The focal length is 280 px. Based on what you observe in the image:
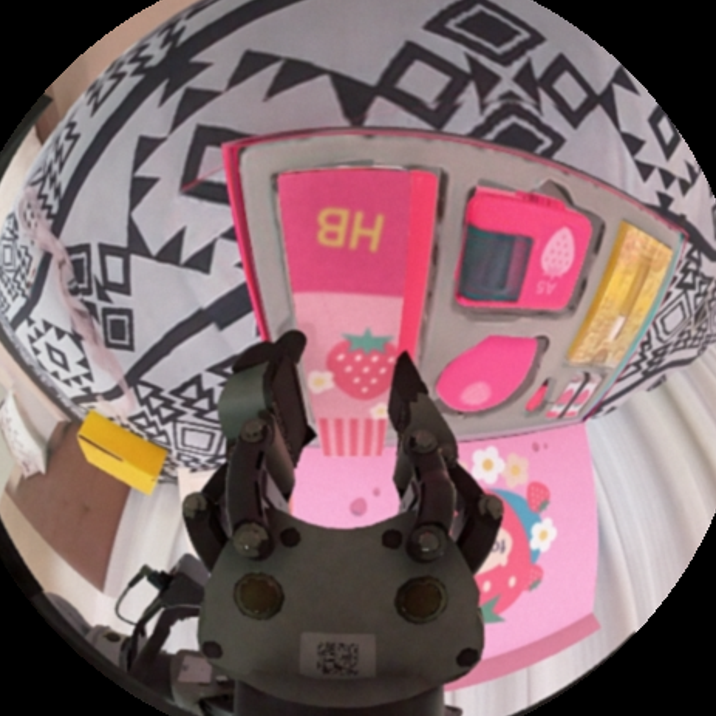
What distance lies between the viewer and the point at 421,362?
174mm

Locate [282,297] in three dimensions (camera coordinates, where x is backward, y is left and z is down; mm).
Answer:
(-140, 40, -32)

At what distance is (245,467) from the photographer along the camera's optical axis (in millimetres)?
65

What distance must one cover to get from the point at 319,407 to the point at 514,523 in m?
0.216

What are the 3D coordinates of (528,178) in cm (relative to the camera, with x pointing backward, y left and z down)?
(-9.5, -8.2, -8.5)

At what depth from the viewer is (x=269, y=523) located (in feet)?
0.201

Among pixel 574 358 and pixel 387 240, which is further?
pixel 574 358

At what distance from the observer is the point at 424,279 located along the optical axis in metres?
0.133

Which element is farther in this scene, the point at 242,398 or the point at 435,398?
the point at 435,398

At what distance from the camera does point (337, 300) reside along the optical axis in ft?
0.331

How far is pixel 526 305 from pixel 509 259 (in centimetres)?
3.5

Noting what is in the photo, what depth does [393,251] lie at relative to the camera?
8.8cm

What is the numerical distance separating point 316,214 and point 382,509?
0.220 metres

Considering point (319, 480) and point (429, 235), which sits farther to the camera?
point (319, 480)

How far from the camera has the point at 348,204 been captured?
0.252 feet

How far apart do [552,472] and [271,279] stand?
0.986 ft

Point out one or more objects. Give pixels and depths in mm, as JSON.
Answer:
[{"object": "pink pencil case", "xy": [354, 327], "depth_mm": 109}, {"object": "pink sharpener", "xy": [511, 254], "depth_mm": 120}, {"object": "pink rounded block", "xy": [501, 359], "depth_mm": 171}, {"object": "yellow cardboard box", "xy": [96, 441], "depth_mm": 299}, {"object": "yellow rectangular block", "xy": [645, 265], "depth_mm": 110}]

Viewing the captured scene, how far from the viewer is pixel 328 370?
12.5 cm
